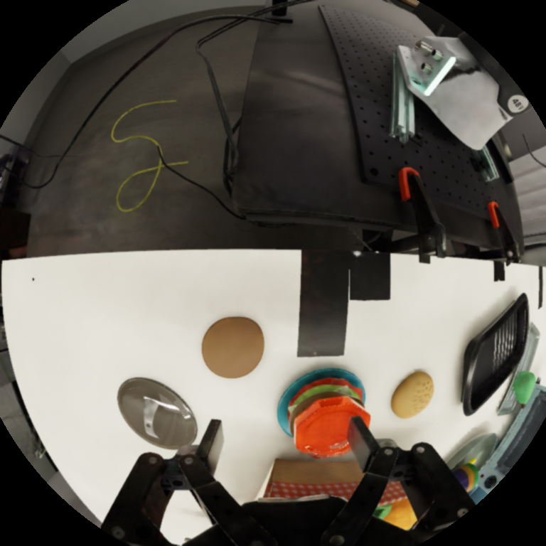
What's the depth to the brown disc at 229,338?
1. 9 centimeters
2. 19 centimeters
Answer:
2. 19 centimeters
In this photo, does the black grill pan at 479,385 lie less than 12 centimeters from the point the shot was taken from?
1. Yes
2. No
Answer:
2. No
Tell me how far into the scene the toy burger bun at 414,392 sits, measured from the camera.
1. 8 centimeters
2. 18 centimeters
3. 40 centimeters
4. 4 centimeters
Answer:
2. 18 centimeters
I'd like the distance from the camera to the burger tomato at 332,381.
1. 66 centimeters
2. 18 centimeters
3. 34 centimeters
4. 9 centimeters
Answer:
2. 18 centimeters
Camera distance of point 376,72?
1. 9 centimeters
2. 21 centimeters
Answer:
2. 21 centimeters
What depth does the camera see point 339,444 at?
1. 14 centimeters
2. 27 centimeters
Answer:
1. 14 centimeters
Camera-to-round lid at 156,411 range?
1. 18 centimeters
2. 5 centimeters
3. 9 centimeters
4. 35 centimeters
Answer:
1. 18 centimeters
